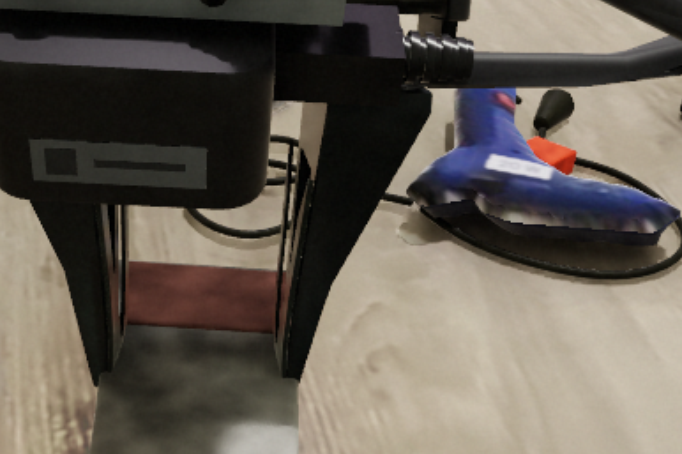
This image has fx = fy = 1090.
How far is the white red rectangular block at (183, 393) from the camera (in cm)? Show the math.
Physical size ~ 4.7 cm
Opposite edges: (97, 393), (298, 393)
Size in the image = 298 - 97 = 201 px
Depth = focal length * physical size / size in the image = 1090 * 4.7 / 201 = 25.5 cm
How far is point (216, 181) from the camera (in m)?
0.157
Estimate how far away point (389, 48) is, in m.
0.159
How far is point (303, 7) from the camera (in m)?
0.150
